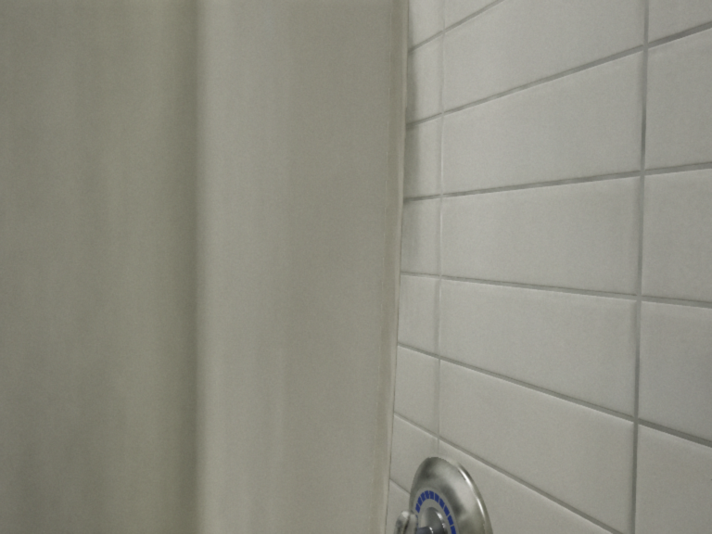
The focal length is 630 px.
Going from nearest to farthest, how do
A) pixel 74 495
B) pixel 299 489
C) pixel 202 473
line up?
pixel 74 495 → pixel 299 489 → pixel 202 473

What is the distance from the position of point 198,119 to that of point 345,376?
0.394 feet

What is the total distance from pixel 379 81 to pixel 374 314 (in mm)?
73

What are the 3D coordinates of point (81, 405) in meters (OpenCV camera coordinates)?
(-0.073, 0.037, 0.168)

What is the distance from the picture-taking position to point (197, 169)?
25.3cm

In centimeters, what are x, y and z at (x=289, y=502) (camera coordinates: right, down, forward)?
(-2.6, 9.2, 24.6)

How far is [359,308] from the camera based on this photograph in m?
0.206

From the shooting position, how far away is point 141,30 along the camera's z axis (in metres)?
0.208

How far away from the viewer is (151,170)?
22.2 centimetres

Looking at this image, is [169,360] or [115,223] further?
[169,360]

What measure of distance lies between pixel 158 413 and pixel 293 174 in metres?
0.103

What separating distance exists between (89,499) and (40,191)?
84 mm

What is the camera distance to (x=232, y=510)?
0.868 ft

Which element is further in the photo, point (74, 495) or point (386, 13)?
point (386, 13)

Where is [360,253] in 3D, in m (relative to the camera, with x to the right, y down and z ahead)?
(0.001, -0.004, 0.206)

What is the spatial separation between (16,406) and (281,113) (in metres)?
0.149

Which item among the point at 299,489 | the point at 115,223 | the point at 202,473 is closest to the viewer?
the point at 115,223

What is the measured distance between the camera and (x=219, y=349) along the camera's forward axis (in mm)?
261

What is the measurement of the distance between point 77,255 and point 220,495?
0.140m

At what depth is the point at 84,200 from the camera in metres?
0.169

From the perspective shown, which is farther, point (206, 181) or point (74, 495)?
point (206, 181)

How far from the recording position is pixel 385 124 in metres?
0.195

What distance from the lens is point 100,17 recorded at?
0.579 ft
